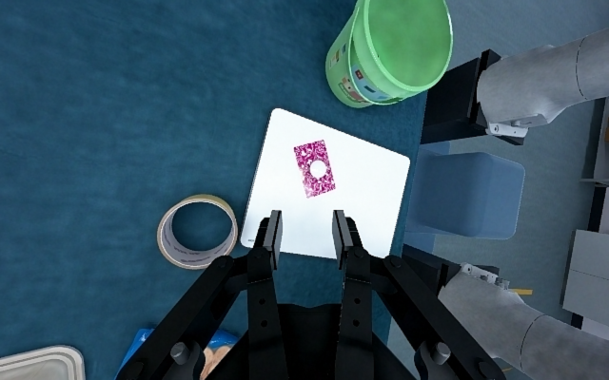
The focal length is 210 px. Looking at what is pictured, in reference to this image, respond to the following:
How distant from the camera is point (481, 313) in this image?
0.412 meters

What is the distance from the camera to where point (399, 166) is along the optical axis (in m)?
0.412

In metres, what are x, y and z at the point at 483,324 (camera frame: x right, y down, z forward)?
(0.345, 0.259, 0.404)

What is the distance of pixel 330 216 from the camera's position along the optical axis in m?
0.364

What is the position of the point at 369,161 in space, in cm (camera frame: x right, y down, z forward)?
(12.0, -5.2, 38.5)

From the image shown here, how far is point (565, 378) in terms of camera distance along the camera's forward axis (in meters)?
0.308

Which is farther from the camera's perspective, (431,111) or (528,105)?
(431,111)

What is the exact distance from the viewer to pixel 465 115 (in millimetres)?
487

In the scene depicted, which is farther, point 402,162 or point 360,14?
point 402,162

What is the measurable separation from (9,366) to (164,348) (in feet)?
1.103

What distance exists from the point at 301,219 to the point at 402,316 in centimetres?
24.4

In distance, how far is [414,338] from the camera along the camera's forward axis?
97mm

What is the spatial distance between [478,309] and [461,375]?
482mm

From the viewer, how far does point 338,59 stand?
301 mm

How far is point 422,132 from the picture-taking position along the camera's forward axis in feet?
2.074

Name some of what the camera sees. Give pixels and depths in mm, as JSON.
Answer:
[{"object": "yellow tape roll", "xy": [184, 256], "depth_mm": 262}, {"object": "pink patterned rectangle", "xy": [326, 181], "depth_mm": 354}]

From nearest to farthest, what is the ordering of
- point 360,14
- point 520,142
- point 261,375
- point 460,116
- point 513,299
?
point 261,375 → point 360,14 → point 513,299 → point 460,116 → point 520,142

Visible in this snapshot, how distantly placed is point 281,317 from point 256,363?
0.069ft
